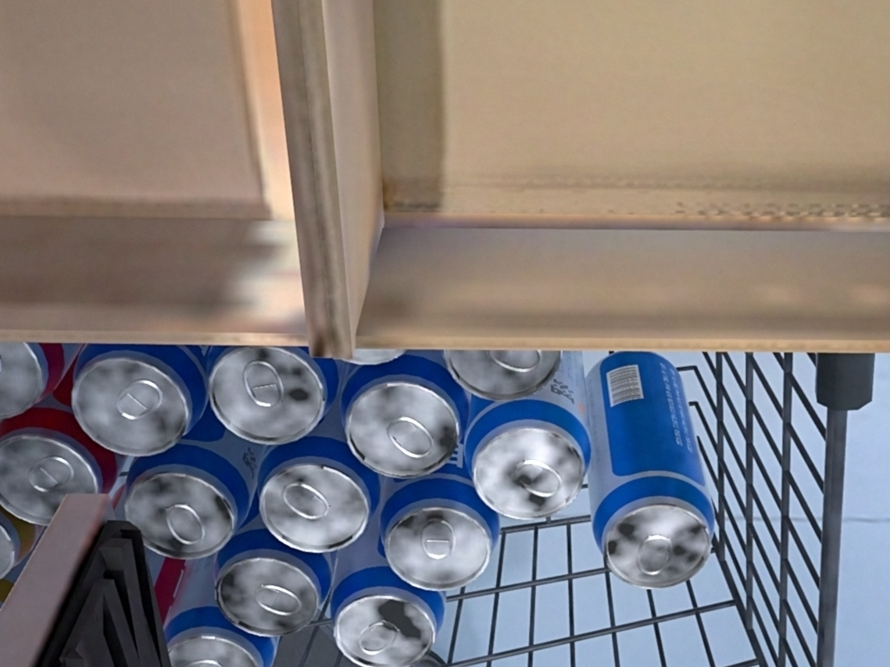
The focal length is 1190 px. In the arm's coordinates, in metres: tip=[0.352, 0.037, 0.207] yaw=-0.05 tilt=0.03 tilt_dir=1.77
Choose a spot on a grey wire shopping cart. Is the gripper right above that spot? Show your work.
Grey wire shopping cart: at (852, 390)
Going straight down, the gripper lands at: (525, 35)
Gap right in the picture ≈ 0.124 m
Gap up in the picture ≈ -0.156 m
Picture right, in the arm's axes = (cos(yaw), sin(yaw)) = (cos(-0.05), sin(-0.05)) = (0.999, -0.050)
Picture up, in the arm's axes = (-sin(yaw), cos(yaw)) = (0.050, 0.999)
Move = gap right × picture right + gap up × picture up = 0.124 × (0.999, -0.050) + (-0.156) × (0.050, 0.999) = (0.116, -0.162) m
Goal = tip + move = (0.352, 0.037) + (0.116, -0.162) = (0.468, -0.125) m
Distance to move = √(0.116² + (-0.162)²) = 0.199 m
Lined up (within 0.02 m)? 0.199 ≥ 0.02, so no
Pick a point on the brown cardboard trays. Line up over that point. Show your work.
Brown cardboard trays: at (126, 296)
Going straight down, the gripper lands at: (525, 35)
Gap right in the picture ≈ -0.088 m
Gap up in the picture ≈ -0.044 m
Picture right, in the arm's axes = (cos(yaw), sin(yaw)) = (cos(-0.05), sin(-0.05)) = (0.999, -0.050)
Picture up, in the arm's axes = (-sin(yaw), cos(yaw)) = (0.050, 0.999)
Move = gap right × picture right + gap up × picture up = -0.088 × (0.999, -0.050) + (-0.044) × (0.050, 0.999) = (-0.090, -0.040) m
Goal = tip + move = (0.352, 0.037) + (-0.090, -0.040) = (0.262, -0.003) m
Distance to move = √((-0.090)² + (-0.040)²) = 0.098 m
Lined up already (within 0.02 m)? 0.098 ≥ 0.02, so no
